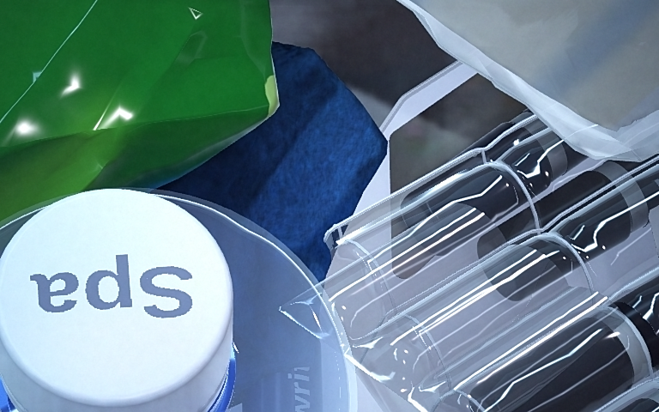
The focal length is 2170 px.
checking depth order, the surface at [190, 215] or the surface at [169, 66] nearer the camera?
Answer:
surface at [190, 215]
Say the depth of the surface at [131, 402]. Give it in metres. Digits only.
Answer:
0.261
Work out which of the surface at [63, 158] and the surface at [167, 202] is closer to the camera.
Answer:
surface at [167, 202]
